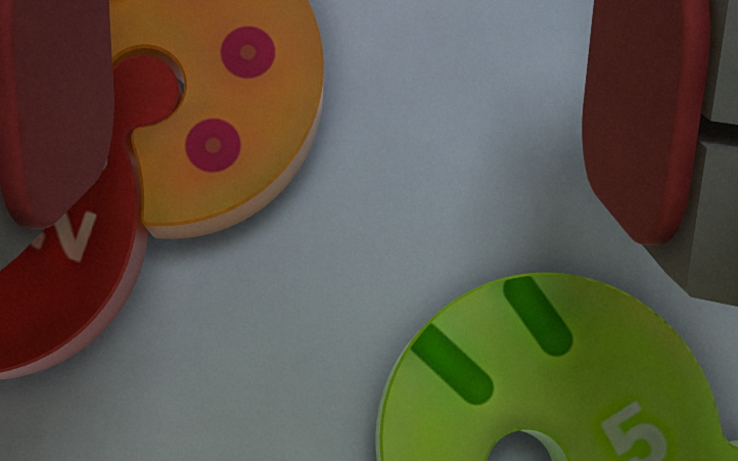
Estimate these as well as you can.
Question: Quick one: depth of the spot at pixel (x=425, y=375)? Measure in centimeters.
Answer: Depth: 17 cm.

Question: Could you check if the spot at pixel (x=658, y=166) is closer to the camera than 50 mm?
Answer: No

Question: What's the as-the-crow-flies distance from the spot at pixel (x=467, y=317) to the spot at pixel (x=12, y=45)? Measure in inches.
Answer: roughly 3 in

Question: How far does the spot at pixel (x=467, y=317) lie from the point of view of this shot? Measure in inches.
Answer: Roughly 7 in from the viewpoint.

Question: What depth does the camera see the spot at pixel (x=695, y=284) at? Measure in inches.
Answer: The depth is 4 in.

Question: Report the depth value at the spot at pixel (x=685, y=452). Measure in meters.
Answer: Looks like 0.17 m.

